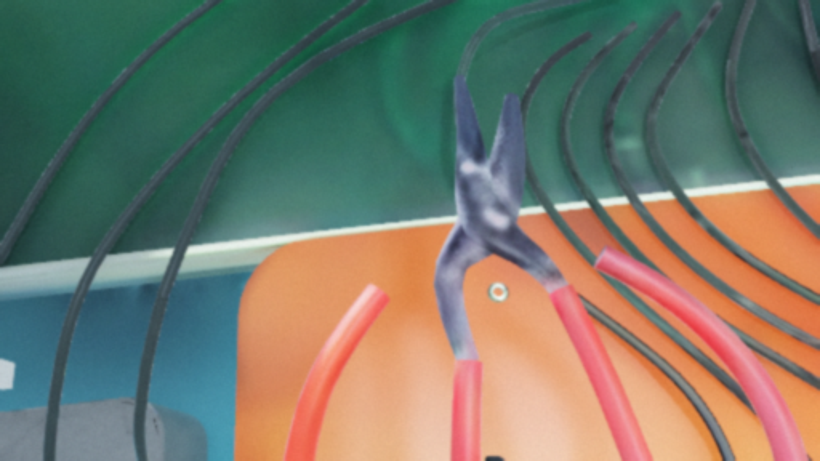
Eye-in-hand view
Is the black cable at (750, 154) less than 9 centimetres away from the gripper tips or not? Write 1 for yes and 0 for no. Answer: 0
